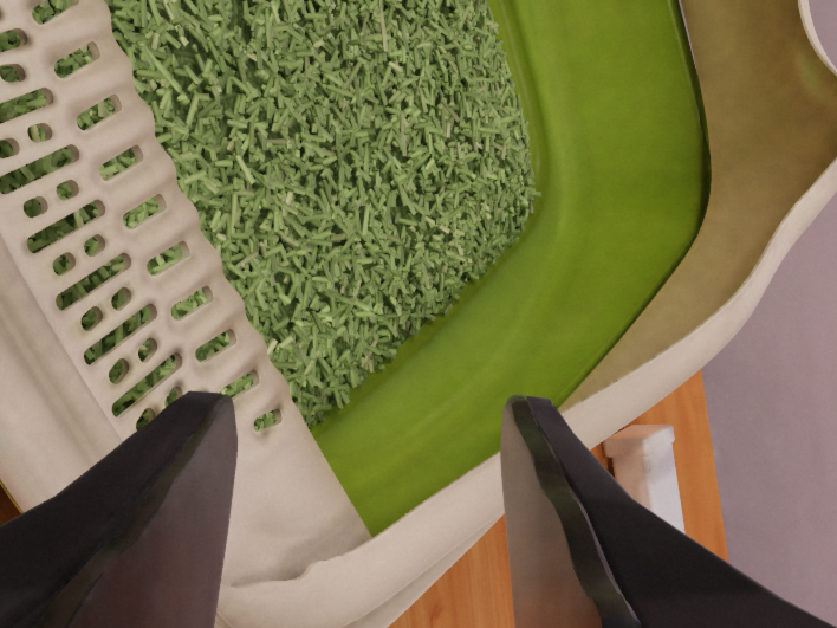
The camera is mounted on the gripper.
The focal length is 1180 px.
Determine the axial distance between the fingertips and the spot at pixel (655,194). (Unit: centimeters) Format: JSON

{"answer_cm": 28.3}

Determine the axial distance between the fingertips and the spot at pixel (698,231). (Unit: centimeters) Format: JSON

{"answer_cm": 25.4}

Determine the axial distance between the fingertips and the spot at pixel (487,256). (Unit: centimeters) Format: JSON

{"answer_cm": 25.2}

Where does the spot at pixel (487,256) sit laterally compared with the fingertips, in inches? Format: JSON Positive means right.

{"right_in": 0.8}

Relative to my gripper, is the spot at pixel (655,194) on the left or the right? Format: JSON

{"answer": "right"}

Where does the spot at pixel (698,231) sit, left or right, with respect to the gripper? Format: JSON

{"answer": "right"}

